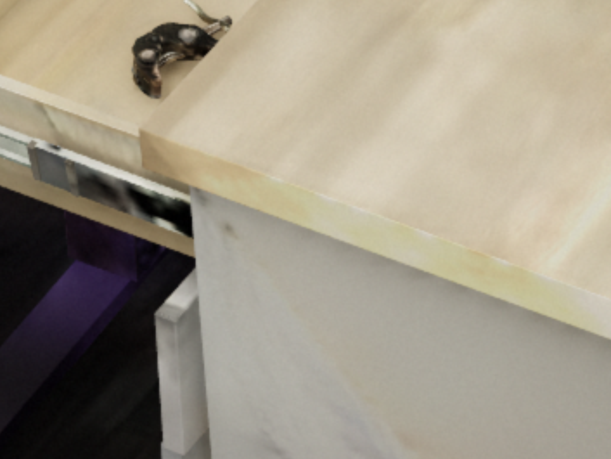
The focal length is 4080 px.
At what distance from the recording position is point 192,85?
2.914m

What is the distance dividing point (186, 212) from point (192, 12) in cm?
28.2

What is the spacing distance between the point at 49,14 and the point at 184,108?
0.355m

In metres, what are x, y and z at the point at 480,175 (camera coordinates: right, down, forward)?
(0.121, -0.037, 2.832)

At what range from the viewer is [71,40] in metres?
3.195

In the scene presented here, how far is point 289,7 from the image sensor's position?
9.767 ft

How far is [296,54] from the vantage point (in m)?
2.937

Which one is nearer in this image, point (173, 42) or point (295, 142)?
point (295, 142)

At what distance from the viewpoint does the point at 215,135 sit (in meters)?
2.872

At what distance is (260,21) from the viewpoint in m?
2.966

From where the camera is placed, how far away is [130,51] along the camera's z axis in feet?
10.445

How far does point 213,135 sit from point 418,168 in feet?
0.487

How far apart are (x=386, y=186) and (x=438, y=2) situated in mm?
206

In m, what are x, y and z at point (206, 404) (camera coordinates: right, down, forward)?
(-0.075, 0.134, 3.115)

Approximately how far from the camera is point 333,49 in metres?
2.940

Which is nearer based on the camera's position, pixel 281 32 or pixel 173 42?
pixel 281 32

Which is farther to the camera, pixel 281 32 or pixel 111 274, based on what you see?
pixel 111 274
